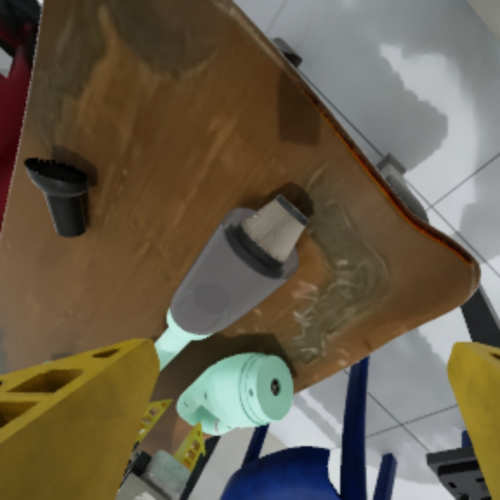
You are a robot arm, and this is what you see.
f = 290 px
Prompt: Which way is the black brush nozzle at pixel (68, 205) from the gripper, left or right?
Response: left

Prompt: how far till the fingertips are even with the black brush nozzle
I need it in m.
Response: 0.244 m

Prompt: Horizontal and vertical move so the jaws point at pixel (261, 167)? I need it in m.
Response: left by 0.038 m, up by 0.015 m

Prompt: how far is the smoky clear dust cup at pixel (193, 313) away from the gripper tips
I need it in m.
Response: 0.206 m

